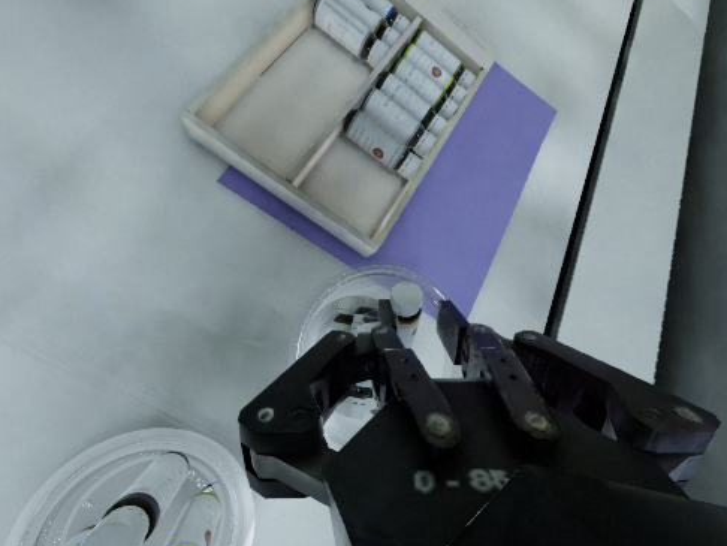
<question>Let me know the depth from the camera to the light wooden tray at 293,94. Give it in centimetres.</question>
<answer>27.5 centimeters.</answer>
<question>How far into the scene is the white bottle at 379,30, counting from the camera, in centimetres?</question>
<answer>29.5 centimeters.</answer>
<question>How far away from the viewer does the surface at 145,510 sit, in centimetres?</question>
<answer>12.8 centimeters.</answer>
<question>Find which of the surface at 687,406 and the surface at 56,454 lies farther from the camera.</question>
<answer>The surface at 56,454.</answer>
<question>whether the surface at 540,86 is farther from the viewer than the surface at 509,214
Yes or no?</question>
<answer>Yes.</answer>
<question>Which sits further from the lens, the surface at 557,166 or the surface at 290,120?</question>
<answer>The surface at 557,166.</answer>
